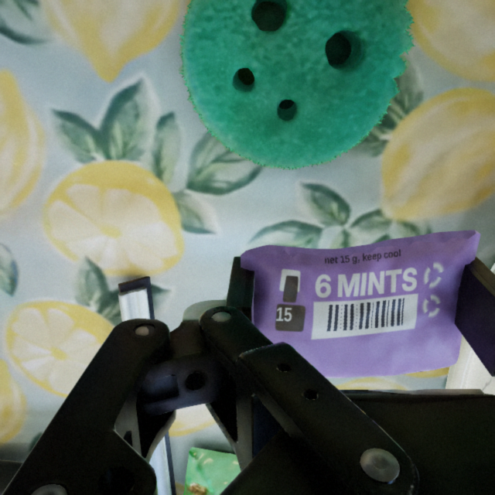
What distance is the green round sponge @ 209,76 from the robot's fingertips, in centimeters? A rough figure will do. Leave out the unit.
10
